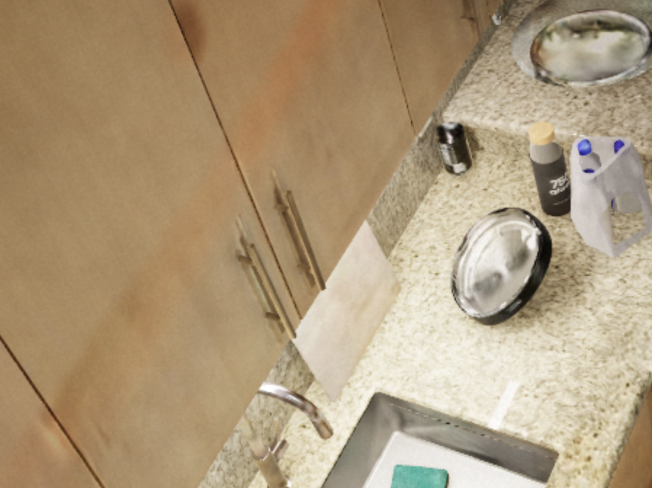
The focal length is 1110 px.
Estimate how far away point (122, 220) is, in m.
1.28
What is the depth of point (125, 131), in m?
1.26
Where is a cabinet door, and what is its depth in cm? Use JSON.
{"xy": [118, 204], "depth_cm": 127.0}
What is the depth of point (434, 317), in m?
2.31
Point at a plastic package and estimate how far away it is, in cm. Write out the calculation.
Position in the image: (600, 180)
Opposite edges: (591, 136), (623, 251)
Size in pixels = √((623 − 591)² + (251 − 136)²) = 119 px
Real size ≈ 24.2 cm
Depth = focal length × real size ÷ size in pixels = 1110 × 24.2 ÷ 119 = 225.7 cm
